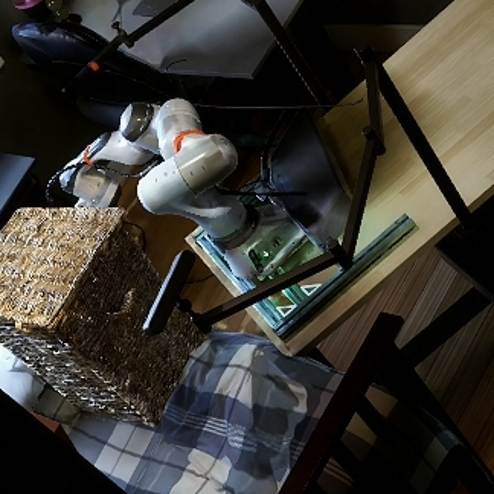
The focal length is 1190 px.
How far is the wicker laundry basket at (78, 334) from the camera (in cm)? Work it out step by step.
Real size ≈ 58.4 cm
Edge pixels: (1, 229), (182, 373)
Size in pixels = √((182 − 1)² + (373 − 229)²) = 231 px
Distance from the camera = focal length × real size / size in pixels = 1190 × 58.4 / 231 = 300.8 cm
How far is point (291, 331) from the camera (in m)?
2.867
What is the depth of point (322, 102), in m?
3.236
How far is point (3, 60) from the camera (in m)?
4.397
